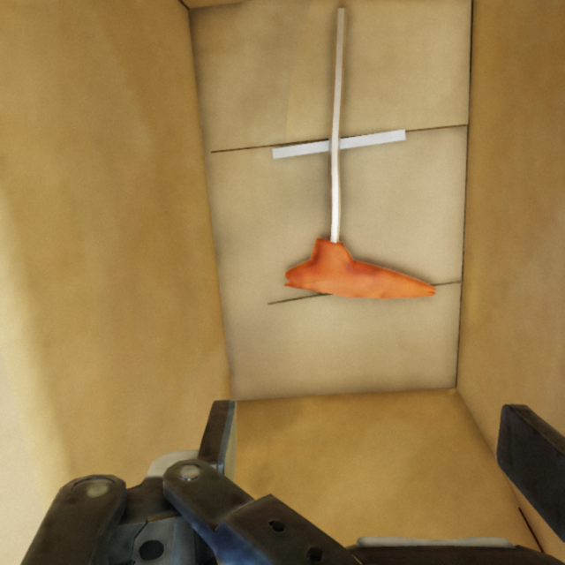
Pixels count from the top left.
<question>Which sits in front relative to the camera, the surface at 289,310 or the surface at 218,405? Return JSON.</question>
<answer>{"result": "surface at 218,405"}</answer>
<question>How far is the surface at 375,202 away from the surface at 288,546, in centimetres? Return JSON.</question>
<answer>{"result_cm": 32.7}</answer>
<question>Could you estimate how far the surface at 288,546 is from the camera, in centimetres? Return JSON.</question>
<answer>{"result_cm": 7.8}</answer>
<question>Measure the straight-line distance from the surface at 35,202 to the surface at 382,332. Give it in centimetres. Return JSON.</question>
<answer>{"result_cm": 32.2}</answer>
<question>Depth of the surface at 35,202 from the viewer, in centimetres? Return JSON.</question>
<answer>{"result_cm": 14.3}</answer>
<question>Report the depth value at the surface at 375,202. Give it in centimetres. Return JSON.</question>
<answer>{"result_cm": 37.8}</answer>
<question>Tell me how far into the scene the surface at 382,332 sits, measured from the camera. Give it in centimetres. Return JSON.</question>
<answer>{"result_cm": 41.2}</answer>
